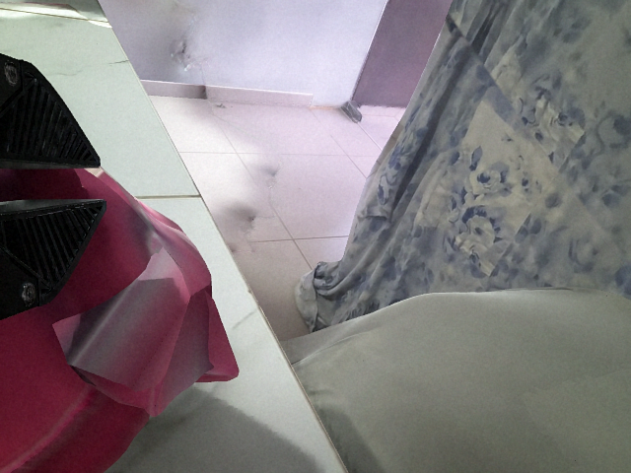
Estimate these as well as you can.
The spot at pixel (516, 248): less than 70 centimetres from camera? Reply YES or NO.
NO

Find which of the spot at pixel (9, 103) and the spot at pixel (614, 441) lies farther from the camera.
The spot at pixel (614, 441)

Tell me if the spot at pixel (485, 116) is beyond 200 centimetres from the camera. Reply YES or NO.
NO

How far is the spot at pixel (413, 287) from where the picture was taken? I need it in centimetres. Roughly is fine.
Roughly 171 centimetres

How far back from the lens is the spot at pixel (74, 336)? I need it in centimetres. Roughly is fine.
Roughly 19 centimetres

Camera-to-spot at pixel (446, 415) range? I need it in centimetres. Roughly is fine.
Roughly 51 centimetres

